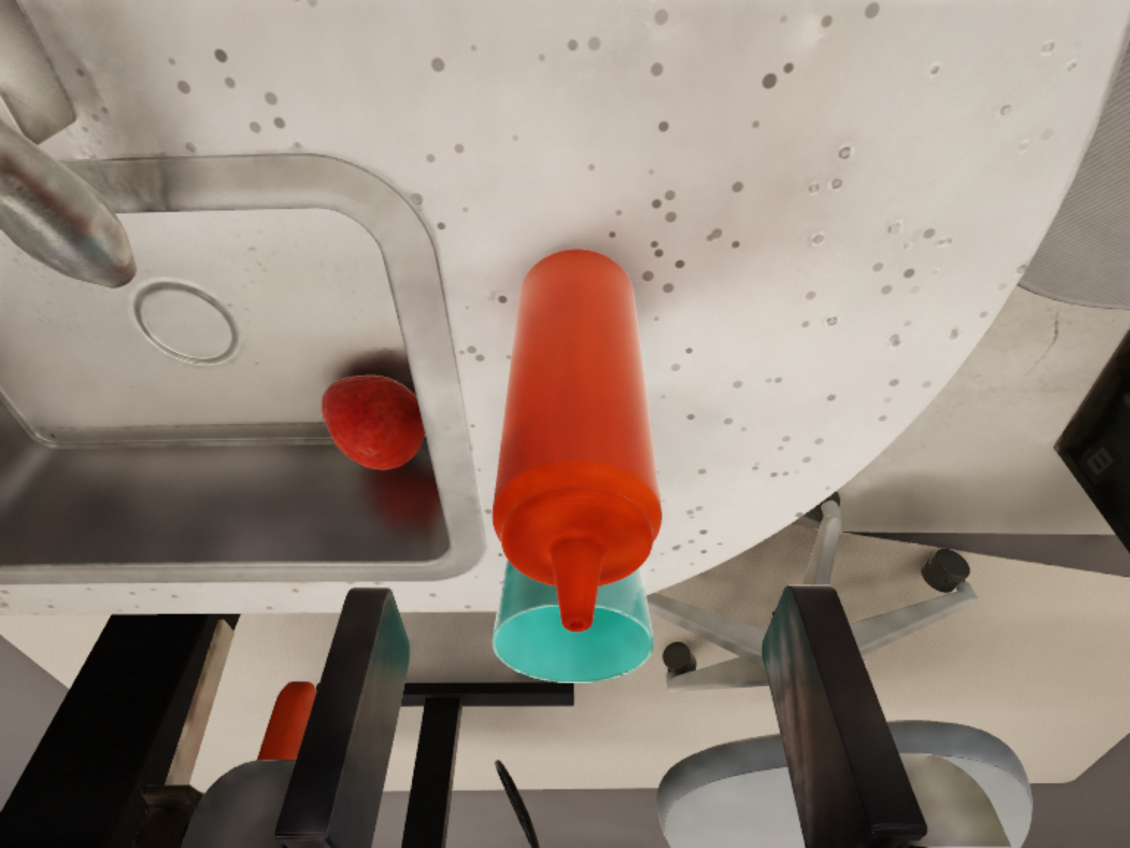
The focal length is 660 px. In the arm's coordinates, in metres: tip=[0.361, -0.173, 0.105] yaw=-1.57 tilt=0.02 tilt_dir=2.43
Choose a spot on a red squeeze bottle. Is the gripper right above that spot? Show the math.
Red squeeze bottle: at (583, 490)
Going straight down, the gripper lands at: (581, 294)
Error right in the image ≈ -0.001 m
Error up in the image ≈ 0.013 m (measured parallel to the ground, though from here the point appears below the landing spot)
Image right, in the arm's axes = (cos(yaw), sin(yaw)) = (cos(-1.57), sin(-1.57)) = (0.001, -1.000)
Image up, in the arm's axes = (-sin(yaw), cos(yaw)) = (1.000, 0.001)
Move = error right · image right + error up · image up = -0.001 · (0.001, -1.000) + 0.013 · (1.000, 0.001) = (0.013, 0.001) m
Target = tip + move = (0.361, -0.173) + (0.013, 0.001) = (0.374, -0.172) m
Length of the move = √(0.013² + 0.001²) = 0.013 m
Lined up (within 0.02 m)? 0.013 < 0.02, so yes
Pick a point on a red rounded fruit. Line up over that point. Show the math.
Red rounded fruit: at (387, 430)
Going straight down, the gripper lands at: (581, 294)
Error right in the image ≈ -0.078 m
Error up in the image ≈ -0.085 m
Image right, in the arm's axes = (cos(yaw), sin(yaw)) = (cos(-1.57), sin(-1.57)) = (0.001, -1.000)
Image up, in the arm's axes = (-sin(yaw), cos(yaw)) = (1.000, 0.001)
Move = error right · image right + error up · image up = -0.078 · (0.001, -1.000) + (-0.085) · (1.000, 0.001) = (-0.085, 0.078) m
Target = tip + move = (0.361, -0.173) + (-0.085, 0.078) = (0.276, -0.095) m
Length of the move = √((-0.085)² + 0.078²) = 0.115 m
Lined up to begin with (within 0.02 m)? 0.115 ≥ 0.02, so no
